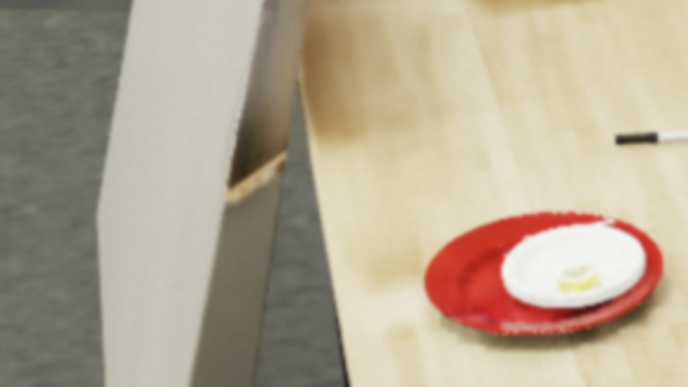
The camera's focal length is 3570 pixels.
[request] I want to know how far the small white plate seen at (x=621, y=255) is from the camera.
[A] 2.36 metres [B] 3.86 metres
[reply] [B] 3.86 metres
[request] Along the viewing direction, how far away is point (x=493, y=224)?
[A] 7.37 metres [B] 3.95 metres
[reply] [B] 3.95 metres
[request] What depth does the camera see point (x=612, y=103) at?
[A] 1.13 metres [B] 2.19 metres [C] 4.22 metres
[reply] [C] 4.22 metres
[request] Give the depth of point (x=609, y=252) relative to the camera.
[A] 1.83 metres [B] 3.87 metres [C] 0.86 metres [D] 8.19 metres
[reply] [B] 3.87 metres
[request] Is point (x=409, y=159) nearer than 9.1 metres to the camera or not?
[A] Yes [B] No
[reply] [A] Yes
